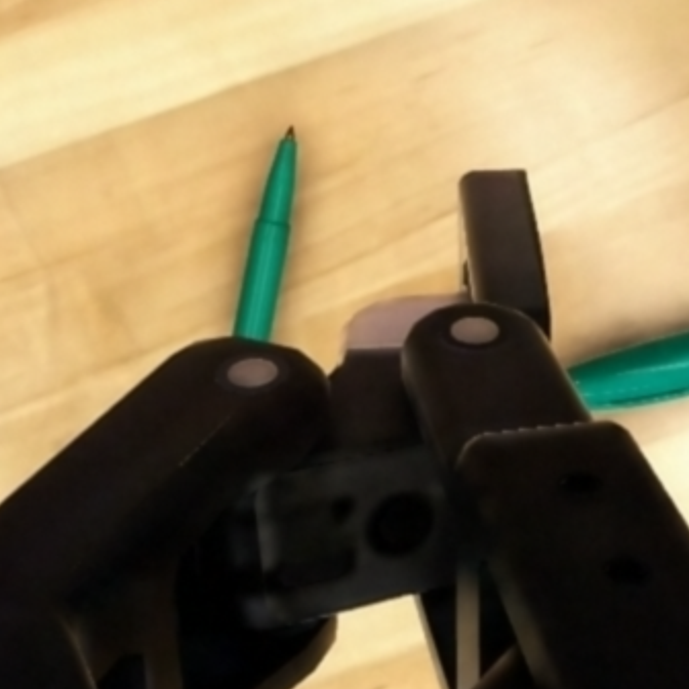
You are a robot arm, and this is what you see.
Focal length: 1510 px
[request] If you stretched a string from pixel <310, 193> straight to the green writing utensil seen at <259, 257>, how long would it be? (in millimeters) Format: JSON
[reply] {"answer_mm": 19}
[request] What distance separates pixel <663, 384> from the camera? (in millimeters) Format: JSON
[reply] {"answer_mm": 324}
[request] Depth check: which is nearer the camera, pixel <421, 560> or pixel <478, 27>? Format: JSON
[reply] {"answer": "pixel <421, 560>"}
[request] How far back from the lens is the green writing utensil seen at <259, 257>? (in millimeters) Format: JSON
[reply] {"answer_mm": 325}
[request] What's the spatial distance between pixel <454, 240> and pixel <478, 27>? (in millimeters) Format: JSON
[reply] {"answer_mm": 47}
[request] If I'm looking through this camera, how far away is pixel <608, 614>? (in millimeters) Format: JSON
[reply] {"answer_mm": 86}
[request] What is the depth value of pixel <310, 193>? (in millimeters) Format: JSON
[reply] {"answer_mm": 331}
